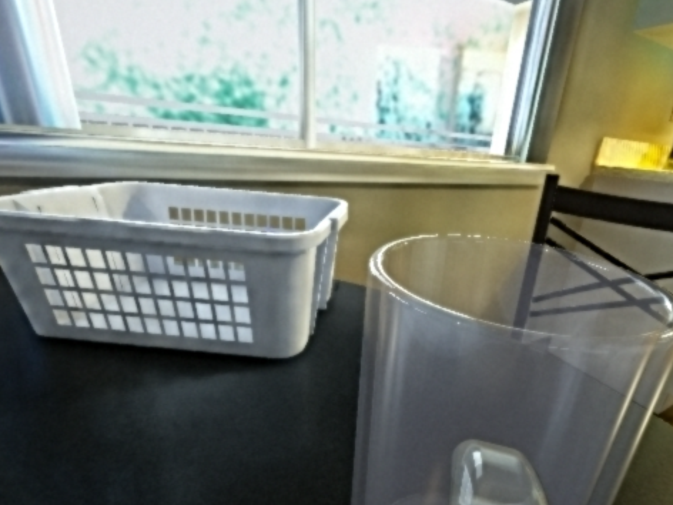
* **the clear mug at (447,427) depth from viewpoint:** 67 mm
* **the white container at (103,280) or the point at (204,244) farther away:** the white container at (103,280)
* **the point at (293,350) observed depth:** 308 mm
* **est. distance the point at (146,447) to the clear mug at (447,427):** 227 mm
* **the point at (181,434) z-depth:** 234 mm
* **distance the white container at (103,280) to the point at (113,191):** 105 mm
